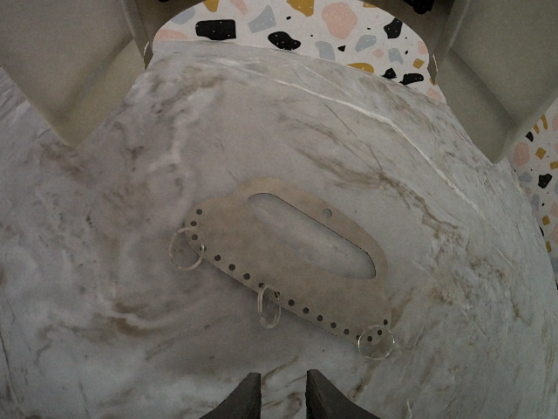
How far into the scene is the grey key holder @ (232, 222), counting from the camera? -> 0.152 metres
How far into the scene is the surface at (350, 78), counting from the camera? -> 0.291 metres
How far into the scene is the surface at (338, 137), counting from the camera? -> 0.222 metres
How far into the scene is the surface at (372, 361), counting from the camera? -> 0.133 metres
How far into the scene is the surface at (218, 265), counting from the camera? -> 0.137 metres
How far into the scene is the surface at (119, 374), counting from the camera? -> 0.094 metres
